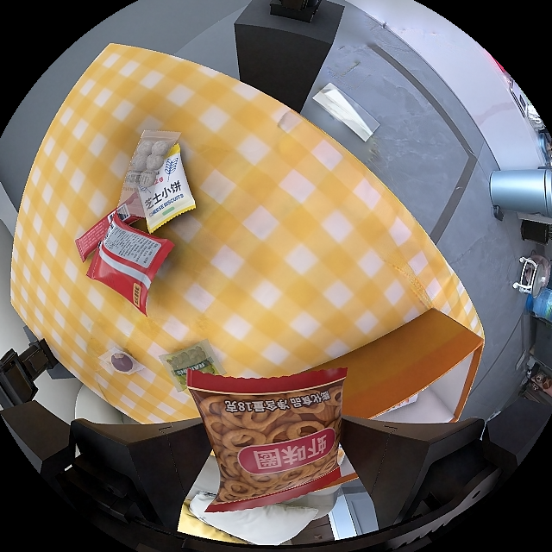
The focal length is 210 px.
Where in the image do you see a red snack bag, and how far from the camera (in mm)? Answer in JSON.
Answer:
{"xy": [121, 251], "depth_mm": 176}

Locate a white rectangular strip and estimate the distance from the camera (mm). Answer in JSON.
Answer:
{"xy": [361, 123], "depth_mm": 526}

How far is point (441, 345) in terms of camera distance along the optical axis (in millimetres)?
198

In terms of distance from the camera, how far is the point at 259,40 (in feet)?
0.568

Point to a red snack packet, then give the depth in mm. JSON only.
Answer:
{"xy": [96, 235], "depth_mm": 186}

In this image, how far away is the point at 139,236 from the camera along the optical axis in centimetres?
18.4

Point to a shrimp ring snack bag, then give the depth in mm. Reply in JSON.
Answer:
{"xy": [286, 422], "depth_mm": 73}

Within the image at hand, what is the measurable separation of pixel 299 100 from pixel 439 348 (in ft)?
1.633

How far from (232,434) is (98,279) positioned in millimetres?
229

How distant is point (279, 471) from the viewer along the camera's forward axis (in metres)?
0.064

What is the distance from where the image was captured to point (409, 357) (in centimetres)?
21.0

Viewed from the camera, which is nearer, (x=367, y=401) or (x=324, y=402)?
(x=324, y=402)

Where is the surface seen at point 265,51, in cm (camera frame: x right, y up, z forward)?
(-1.7, 35.0, 19.7)

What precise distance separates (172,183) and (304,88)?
322 mm

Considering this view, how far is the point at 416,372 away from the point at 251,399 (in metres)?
0.206

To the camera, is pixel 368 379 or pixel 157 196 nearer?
pixel 157 196

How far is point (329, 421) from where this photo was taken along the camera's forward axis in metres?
0.080

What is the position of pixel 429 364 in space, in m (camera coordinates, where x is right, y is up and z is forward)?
(0.176, -0.101, 0.185)

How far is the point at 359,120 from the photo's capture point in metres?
0.523

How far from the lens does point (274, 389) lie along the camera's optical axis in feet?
0.289

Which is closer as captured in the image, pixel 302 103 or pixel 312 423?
pixel 312 423
